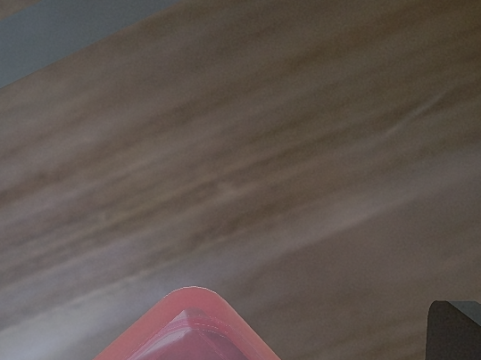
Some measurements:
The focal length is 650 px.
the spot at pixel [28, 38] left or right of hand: Left
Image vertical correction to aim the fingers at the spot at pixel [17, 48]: Up
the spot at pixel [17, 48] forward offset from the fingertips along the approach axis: 0.069 metres
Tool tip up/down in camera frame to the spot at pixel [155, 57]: Up
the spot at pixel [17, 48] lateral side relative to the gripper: Left
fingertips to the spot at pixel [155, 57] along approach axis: 0.069 metres
